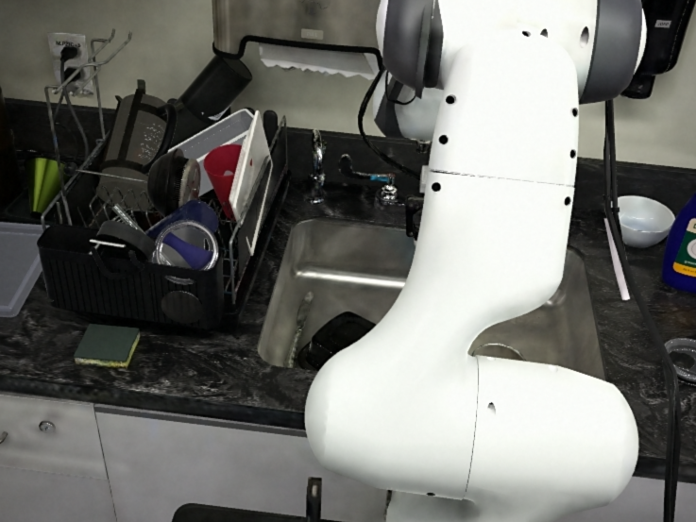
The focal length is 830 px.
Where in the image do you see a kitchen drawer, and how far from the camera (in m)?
[63,445], 1.252 m

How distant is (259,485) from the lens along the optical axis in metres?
1.258

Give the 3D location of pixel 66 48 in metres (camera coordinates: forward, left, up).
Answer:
(1.504, 0.513, 0.387)

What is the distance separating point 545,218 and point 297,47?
0.810 metres

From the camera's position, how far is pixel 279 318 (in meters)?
1.486

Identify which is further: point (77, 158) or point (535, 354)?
point (77, 158)

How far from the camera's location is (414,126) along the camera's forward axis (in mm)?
1057

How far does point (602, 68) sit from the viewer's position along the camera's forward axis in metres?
0.645

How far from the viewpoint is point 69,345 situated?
48.25 inches

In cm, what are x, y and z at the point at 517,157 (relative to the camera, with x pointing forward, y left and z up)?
(56.7, -11.7, 7.1)

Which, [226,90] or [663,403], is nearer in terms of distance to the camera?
[663,403]

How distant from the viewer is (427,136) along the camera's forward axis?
3.513 ft

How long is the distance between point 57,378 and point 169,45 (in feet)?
2.144

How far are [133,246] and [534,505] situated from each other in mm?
707

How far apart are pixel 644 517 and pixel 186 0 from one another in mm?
1124

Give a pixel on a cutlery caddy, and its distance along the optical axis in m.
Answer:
(60, 246), 1.214 m

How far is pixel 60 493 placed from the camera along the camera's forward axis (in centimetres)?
133.1

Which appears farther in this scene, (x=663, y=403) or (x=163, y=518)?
(x=163, y=518)

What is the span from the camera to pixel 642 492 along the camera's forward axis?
1.172 metres
